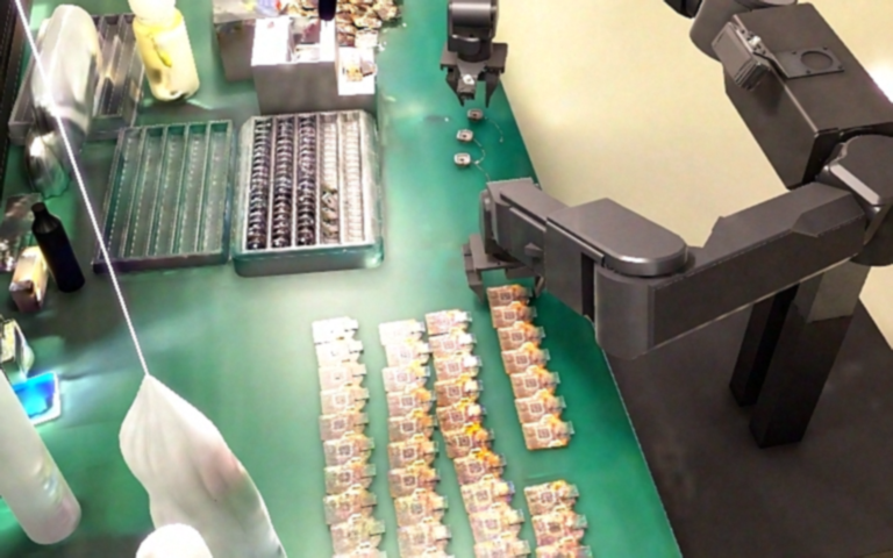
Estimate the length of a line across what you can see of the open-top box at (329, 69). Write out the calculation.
Physical size ≈ 20.5 cm
Edges: (251, 61), (376, 75)
Size in the image = √((376 − 251)² + (75 − 61)²) = 126 px
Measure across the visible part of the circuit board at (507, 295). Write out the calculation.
Physical size ≈ 6.1 cm
Edges: (488, 297), (532, 293)
Size in the image = √((532 − 488)² + (297 − 293)²) = 44 px
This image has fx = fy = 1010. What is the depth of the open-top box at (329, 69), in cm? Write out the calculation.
Distance = focal length × physical size / size in the image = 1010 × 20.5 / 126 = 164.3 cm
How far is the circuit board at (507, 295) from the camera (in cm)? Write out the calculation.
Distance = focal length × physical size / size in the image = 1010 × 6.1 / 44 = 140.0 cm
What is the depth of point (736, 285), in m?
1.022
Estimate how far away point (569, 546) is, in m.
1.157
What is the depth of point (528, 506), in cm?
119.9
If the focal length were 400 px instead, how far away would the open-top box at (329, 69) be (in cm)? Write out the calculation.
Distance = focal length × physical size / size in the image = 400 × 20.5 / 126 = 65.1 cm
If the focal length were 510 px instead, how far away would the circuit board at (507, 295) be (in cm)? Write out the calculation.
Distance = focal length × physical size / size in the image = 510 × 6.1 / 44 = 70.7 cm
